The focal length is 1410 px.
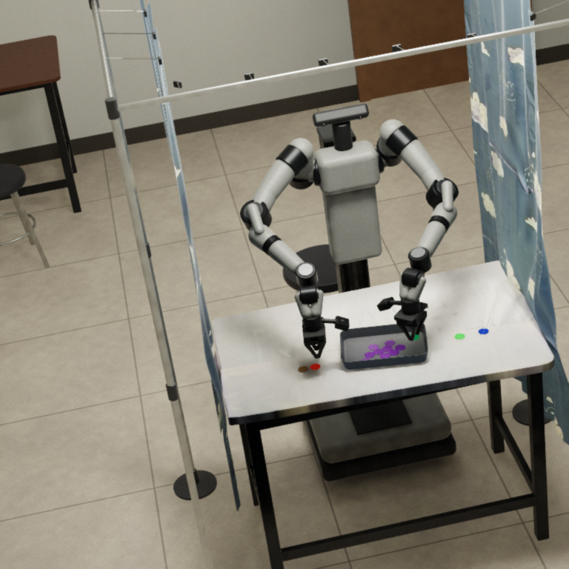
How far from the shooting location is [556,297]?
586.2 cm

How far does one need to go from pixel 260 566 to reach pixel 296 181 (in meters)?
1.290

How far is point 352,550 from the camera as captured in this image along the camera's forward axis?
4.716 m

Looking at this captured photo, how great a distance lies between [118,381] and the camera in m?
5.751

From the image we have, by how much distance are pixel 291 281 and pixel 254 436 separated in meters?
1.238

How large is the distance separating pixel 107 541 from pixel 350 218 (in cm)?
142.1

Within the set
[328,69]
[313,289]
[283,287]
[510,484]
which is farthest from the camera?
[283,287]

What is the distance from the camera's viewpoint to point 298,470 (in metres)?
5.116

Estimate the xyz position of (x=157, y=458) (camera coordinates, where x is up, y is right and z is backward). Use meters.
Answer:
(-0.652, -0.477, -5.285)

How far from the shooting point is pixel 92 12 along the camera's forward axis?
4063 mm

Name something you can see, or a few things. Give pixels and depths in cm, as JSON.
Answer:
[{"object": "dark grey storage tray", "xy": [415, 350], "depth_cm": 435.4}]

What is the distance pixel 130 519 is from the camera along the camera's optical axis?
500.2 centimetres

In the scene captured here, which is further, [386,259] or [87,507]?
[386,259]

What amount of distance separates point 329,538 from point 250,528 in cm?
45.7

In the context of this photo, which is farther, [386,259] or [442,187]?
[386,259]

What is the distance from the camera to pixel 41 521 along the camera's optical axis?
16.589ft

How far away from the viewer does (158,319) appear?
3.763 meters

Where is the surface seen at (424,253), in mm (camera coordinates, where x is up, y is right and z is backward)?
(94, 421, -4219)
